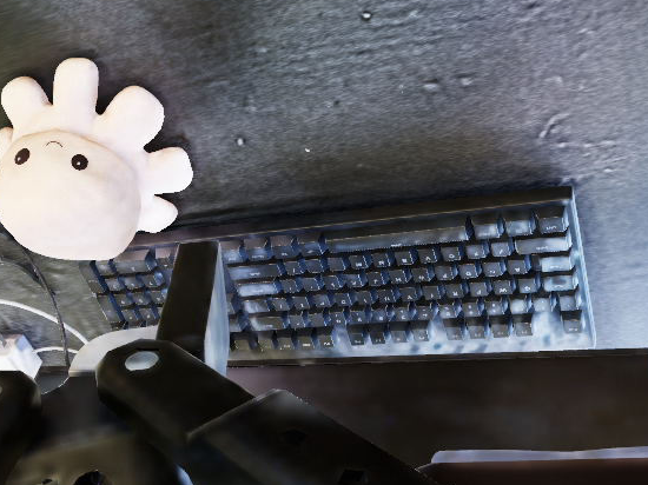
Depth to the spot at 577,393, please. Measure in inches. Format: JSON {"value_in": 25.1}
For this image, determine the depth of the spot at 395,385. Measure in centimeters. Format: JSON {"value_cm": 69.1}
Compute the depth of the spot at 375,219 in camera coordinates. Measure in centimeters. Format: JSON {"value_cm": 71.0}
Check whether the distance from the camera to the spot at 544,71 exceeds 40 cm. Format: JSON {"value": true}
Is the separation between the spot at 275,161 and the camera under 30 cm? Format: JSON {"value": false}
